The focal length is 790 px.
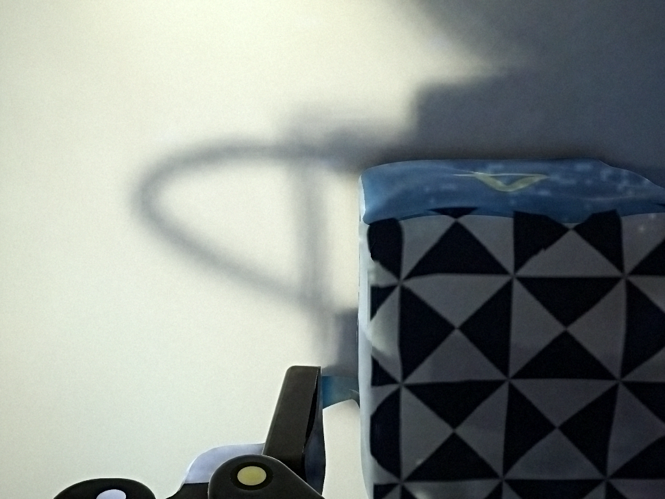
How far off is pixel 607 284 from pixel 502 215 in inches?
1.13

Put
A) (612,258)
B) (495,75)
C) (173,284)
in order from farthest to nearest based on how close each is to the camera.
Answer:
1. (173,284)
2. (495,75)
3. (612,258)

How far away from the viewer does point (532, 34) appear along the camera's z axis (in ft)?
0.786

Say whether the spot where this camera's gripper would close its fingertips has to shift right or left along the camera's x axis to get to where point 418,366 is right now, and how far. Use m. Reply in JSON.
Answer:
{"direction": "left", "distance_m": 0.021}

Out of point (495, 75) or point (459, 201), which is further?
point (495, 75)

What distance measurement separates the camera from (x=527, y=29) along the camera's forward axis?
0.785ft

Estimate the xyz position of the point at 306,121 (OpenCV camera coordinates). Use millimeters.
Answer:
(-8, -40, 250)

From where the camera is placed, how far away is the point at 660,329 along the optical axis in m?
0.179

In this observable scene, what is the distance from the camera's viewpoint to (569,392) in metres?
0.185

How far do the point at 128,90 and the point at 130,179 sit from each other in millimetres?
28

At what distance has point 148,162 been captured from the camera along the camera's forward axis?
25.5 cm

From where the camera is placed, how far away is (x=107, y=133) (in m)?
0.253

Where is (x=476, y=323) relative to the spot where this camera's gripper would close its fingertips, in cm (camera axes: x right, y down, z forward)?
(-0.8, -1.1, 1.4)

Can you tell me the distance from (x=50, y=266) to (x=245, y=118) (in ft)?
0.274

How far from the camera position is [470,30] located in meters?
0.240

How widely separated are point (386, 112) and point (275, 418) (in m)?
0.138

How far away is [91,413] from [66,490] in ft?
0.600

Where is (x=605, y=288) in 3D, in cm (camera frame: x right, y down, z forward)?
(6.1, 0.9, 17.8)

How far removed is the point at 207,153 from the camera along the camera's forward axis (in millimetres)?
254

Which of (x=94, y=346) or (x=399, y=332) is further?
(x=94, y=346)

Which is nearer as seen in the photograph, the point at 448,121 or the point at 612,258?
the point at 612,258

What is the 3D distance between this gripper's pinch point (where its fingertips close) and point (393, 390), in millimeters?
34

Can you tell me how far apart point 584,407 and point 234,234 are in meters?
0.125

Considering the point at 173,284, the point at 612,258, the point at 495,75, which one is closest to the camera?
the point at 612,258

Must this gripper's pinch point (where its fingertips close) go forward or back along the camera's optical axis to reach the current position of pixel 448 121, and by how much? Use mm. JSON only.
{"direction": "forward", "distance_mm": 81}

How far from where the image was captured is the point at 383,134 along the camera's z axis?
9.84 inches

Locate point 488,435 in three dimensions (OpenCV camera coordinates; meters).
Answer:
(0.037, 0.044, 0.189)
